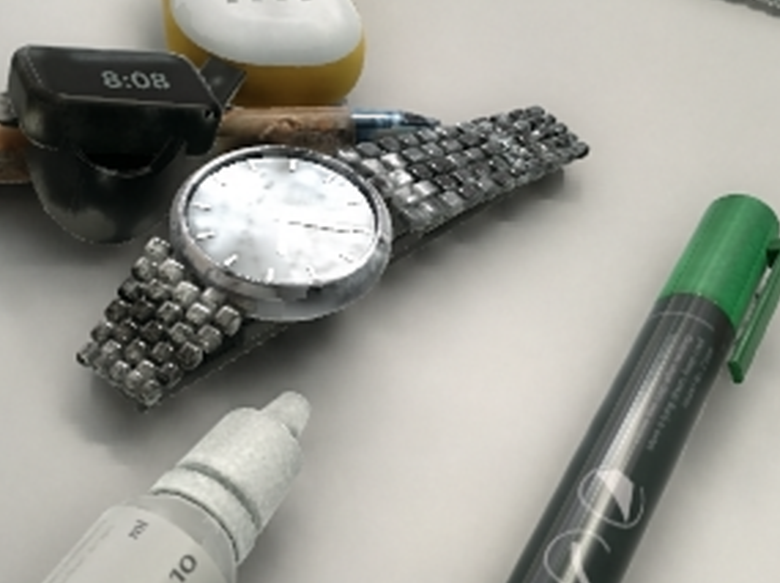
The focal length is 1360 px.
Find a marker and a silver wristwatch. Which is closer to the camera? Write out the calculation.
Marker: pixel (600, 485), depth ~ 21.3 cm
Silver wristwatch: pixel (261, 223), depth ~ 24.0 cm
Depths: 21.3 < 24.0
Closer: marker
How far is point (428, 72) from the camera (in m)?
0.298
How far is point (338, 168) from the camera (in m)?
0.249
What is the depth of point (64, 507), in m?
0.221
